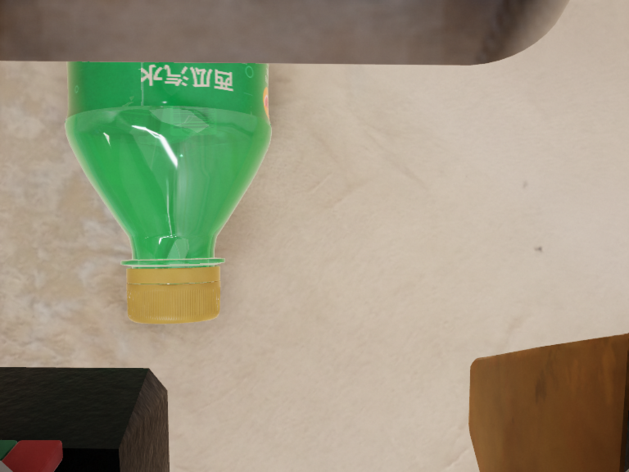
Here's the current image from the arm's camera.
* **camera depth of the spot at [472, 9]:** 3.2 centimeters
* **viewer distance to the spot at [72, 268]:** 22.8 centimeters
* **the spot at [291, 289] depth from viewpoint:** 23.8 centimeters
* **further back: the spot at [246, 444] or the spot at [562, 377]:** the spot at [246, 444]
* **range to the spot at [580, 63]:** 25.4 centimeters
